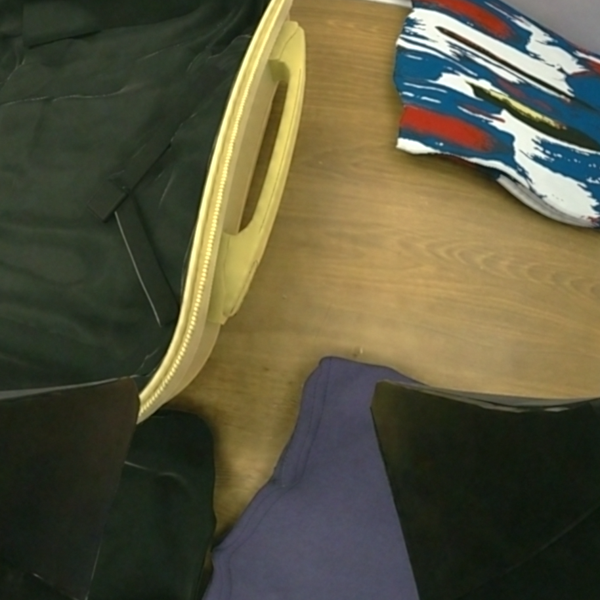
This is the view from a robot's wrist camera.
### what is distance of the point at 405,402 to the camera
8.5 centimeters

### Who's farther from the camera here, the point at 432,341 or the point at 273,77?
the point at 432,341

### Which is further off, the point at 430,285 or the point at 321,440?
the point at 430,285

### In this picture, how far from the camera is the point at 404,10?
33.2 centimeters

### In this picture, how far from the camera is the point at 440,264?
28.6 centimeters

### What distance is there between the point at 321,440 and the point at 405,402?
15.8 centimeters

### Tell me the distance between the point at 430,285 and the point at 404,10.
31.5 centimeters

